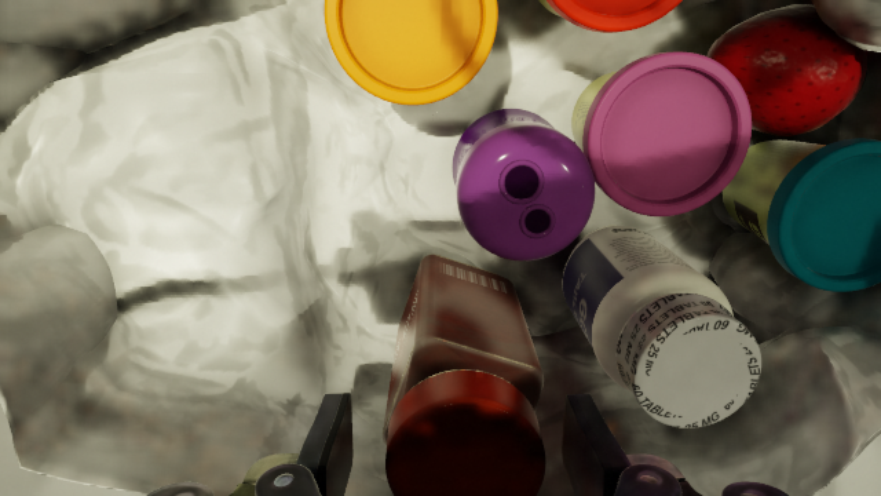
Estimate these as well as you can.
(1) Grasp planning: width of the purple container at (514, 192) (centimetres)? Just the number.
Solution: 4.3
